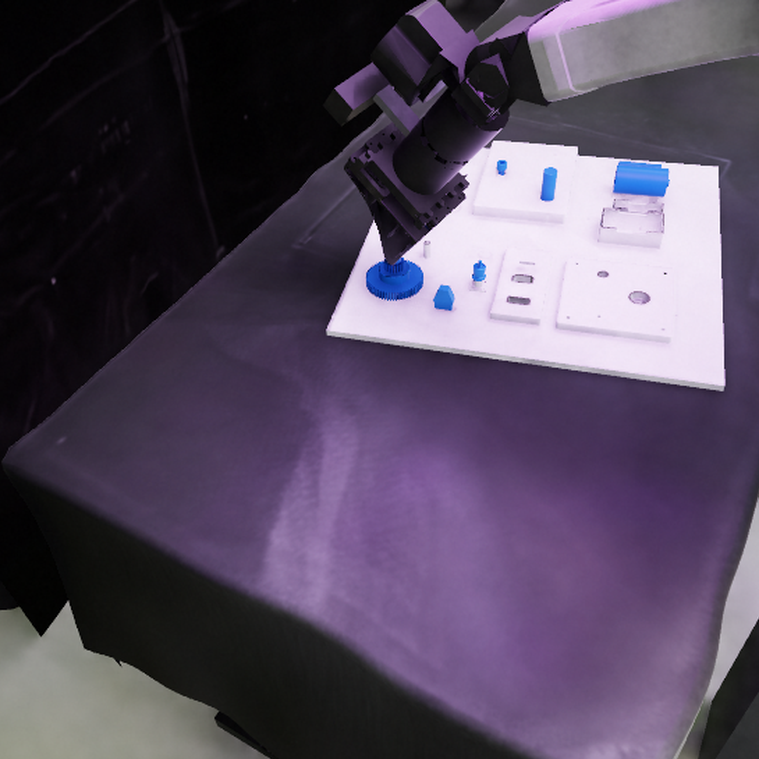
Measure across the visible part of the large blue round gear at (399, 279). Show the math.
Actual size ≈ 6.1 cm
Endpoints: (366, 279), (423, 279)
Size in pixels = 423 − 366 = 57 px
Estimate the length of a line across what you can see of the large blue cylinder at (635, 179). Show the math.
Actual size ≈ 6.1 cm
Endpoints: (614, 178), (669, 183)
Size in pixels = √((669 − 614)² + (183 − 178)²) = 55 px
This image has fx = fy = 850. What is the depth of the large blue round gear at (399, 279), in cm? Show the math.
Depth = focal length × actual size ÷ size in pixels = 850 × 6.1 ÷ 57 = 91.0 cm
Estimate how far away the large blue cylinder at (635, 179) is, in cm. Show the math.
Depth = focal length × actual size ÷ size in pixels = 850 × 6.1 ÷ 55 = 94.3 cm
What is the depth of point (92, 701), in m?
1.42
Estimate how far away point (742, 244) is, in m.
0.94
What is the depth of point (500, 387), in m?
0.81
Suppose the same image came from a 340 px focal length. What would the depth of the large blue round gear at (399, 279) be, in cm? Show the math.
Depth = focal length × actual size ÷ size in pixels = 340 × 6.1 ÷ 57 = 36.4 cm
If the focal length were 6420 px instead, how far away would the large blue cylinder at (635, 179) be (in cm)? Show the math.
Depth = focal length × actual size ÷ size in pixels = 6420 × 6.1 ÷ 55 = 712.0 cm
